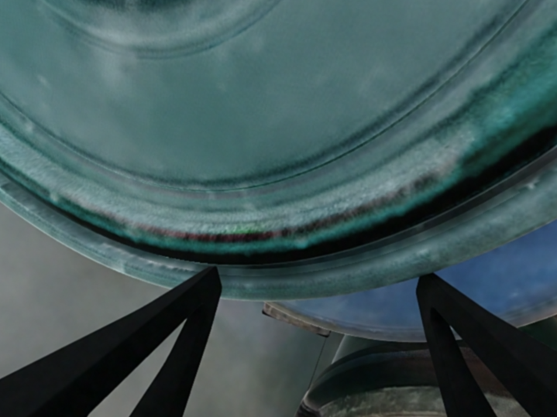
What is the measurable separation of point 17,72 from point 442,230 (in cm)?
22.2

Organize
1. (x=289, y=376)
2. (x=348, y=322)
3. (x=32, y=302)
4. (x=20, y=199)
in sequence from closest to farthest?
1. (x=20, y=199)
2. (x=348, y=322)
3. (x=32, y=302)
4. (x=289, y=376)

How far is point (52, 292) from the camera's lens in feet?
0.970

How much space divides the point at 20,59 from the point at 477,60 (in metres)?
0.211

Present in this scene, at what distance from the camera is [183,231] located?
140 mm

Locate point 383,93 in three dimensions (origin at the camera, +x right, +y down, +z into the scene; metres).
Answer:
(0.039, -0.041, 0.082)

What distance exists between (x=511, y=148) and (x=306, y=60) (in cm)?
7.5

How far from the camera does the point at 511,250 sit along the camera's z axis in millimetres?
212

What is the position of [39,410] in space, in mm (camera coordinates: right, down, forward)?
(-38, 34, 52)

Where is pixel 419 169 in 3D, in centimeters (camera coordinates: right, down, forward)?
(5.3, -1.4, 8.1)

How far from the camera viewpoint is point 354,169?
0.096m

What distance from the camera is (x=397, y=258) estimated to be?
9.0 cm

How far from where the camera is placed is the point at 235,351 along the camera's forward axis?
41.6 cm

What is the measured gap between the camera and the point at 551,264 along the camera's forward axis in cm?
16.8

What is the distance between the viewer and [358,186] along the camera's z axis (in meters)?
0.097

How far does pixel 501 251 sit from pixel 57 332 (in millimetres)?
448

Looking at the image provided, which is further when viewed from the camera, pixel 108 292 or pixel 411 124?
pixel 108 292

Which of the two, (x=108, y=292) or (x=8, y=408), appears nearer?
(x=8, y=408)

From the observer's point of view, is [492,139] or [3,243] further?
[3,243]

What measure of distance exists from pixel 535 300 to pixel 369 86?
226 millimetres

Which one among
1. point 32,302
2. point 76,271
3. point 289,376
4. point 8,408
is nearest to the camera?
point 8,408

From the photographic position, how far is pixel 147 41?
11.8 cm
